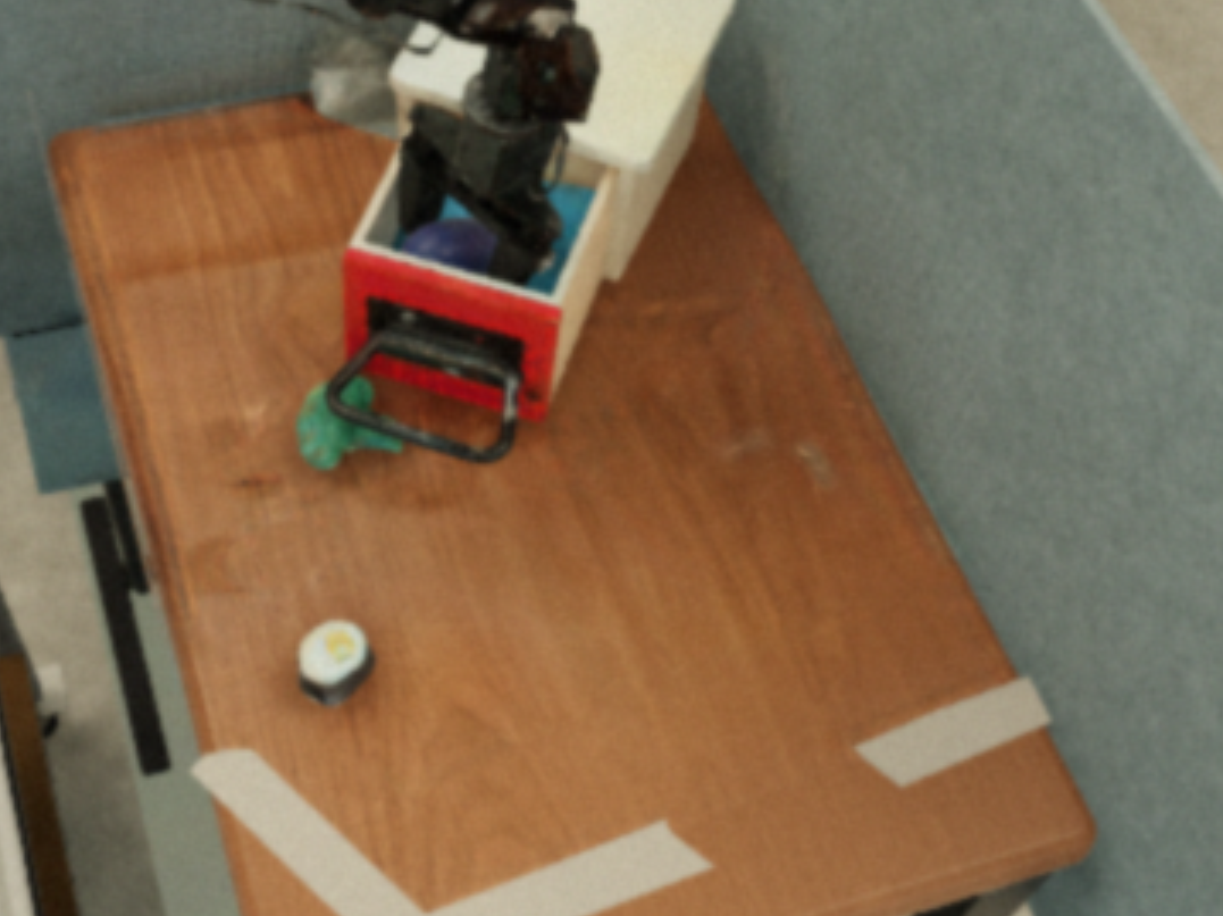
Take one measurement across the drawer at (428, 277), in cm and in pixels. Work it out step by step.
Physical span: about 13.0 cm
Edge pixels: (347, 250), (578, 327)
Span in pixels = sqrt((578 - 347)^2 + (327 - 250)^2) = 243 px
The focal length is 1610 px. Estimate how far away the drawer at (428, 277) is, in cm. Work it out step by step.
Depth = focal length * physical span / span in pixels = 1610 * 13.0 / 243 = 86.1 cm
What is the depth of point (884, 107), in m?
0.808
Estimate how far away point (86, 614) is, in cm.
153.7
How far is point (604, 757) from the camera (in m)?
0.768
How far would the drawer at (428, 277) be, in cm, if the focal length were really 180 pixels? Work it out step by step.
Depth = focal length * physical span / span in pixels = 180 * 13.0 / 243 = 9.6 cm
